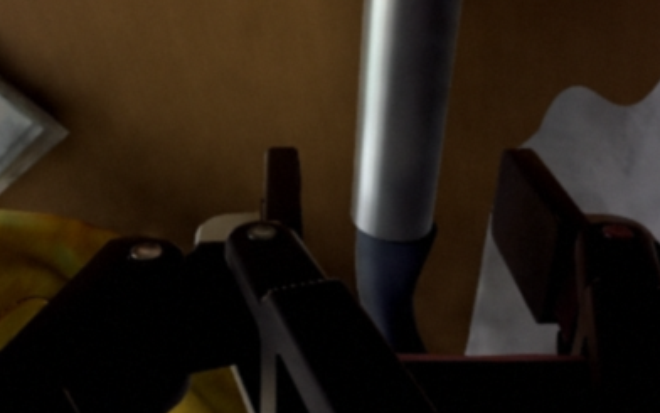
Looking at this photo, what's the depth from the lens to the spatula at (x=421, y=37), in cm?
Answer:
I'd say 17.4 cm.
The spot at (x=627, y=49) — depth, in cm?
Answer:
Maybe 21.0 cm.
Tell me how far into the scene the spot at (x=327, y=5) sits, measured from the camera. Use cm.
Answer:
Around 20.6 cm.
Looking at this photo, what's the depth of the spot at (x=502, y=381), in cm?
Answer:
It's 10.0 cm away.
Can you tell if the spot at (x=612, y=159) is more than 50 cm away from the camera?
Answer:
No
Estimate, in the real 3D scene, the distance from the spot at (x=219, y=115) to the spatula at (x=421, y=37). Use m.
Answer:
0.080 m or so.
